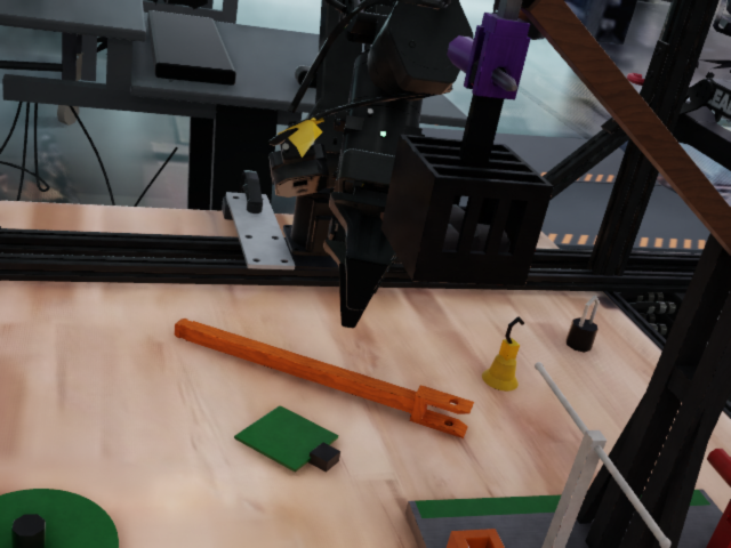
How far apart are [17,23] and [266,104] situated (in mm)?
412

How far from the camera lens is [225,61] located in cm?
150.9

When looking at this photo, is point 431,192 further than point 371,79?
No

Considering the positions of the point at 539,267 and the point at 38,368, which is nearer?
the point at 38,368

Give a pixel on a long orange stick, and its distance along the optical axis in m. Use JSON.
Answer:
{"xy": [238, 348], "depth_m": 0.735}

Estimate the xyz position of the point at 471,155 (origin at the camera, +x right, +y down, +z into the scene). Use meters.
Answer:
(0.050, -0.056, 0.388)

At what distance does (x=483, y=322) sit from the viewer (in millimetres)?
882

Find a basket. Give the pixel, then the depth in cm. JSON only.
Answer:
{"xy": [417, 179], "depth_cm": 38.1}

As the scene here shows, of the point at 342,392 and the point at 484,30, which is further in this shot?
the point at 342,392

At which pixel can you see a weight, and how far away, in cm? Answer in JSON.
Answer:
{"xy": [581, 325], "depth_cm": 85.5}

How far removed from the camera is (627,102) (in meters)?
0.39

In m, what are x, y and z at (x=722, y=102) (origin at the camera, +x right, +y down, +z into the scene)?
(0.491, -0.236, 1.133)

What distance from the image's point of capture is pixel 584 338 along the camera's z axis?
2.804ft

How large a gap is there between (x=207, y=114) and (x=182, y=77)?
0.252ft

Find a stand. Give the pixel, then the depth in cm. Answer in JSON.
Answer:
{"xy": [674, 473], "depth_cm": 50.7}

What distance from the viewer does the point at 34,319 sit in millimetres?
740

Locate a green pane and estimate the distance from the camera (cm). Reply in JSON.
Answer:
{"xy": [283, 426], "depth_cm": 66.1}

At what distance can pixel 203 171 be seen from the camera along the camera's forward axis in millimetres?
2024

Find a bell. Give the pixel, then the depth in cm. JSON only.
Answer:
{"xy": [491, 377], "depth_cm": 77.5}

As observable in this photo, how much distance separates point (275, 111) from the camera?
1.48 meters

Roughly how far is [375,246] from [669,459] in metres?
0.23

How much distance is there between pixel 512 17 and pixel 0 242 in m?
0.64

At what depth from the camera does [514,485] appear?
0.65 meters
